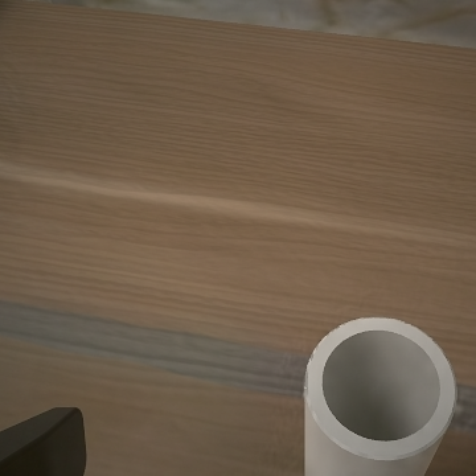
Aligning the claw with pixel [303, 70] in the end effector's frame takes 1 centimetre left and 7 centimetres up.
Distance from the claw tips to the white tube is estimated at 3 centimetres.
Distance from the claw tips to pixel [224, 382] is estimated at 23 centimetres.
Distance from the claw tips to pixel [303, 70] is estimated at 38 centimetres.
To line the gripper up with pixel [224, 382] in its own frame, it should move 5 centimetres left and 9 centimetres down.
